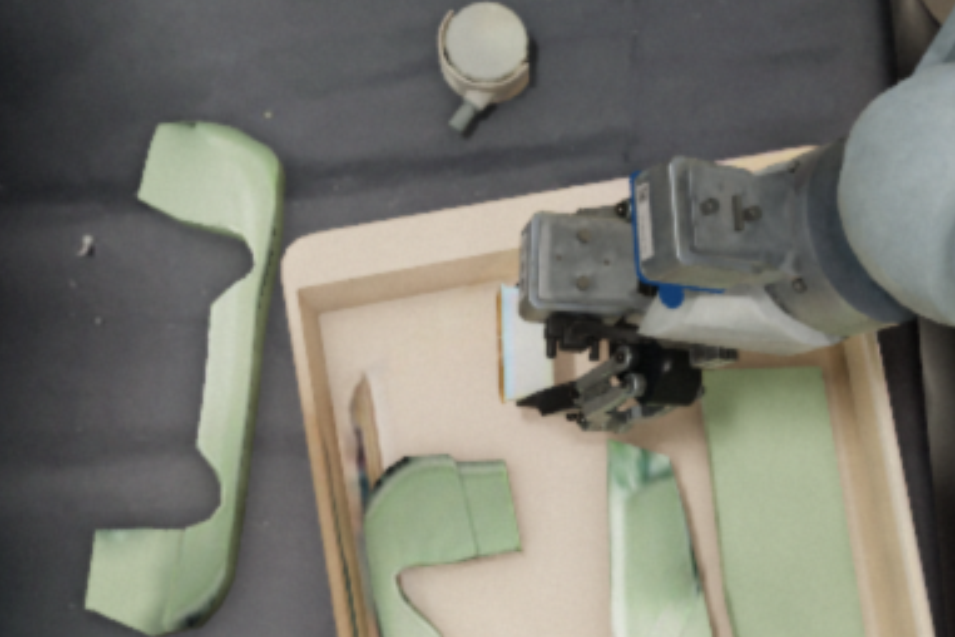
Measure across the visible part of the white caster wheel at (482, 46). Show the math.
Physical size ~ 5.3 cm
Edge pixels: (479, 2), (486, 104)
Size in pixels = sqrt((486 - 479)**2 + (104 - 2)**2) = 102 px
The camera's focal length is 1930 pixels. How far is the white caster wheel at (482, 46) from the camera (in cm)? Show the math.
Distance = focal length * physical size / size in pixels = 1930 * 5.3 / 102 = 100.3 cm
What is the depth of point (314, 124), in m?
1.02
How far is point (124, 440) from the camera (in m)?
0.97
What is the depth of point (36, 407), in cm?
96.5
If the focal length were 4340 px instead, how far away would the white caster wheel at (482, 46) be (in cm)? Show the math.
Distance = focal length * physical size / size in pixels = 4340 * 5.3 / 102 = 225.5 cm
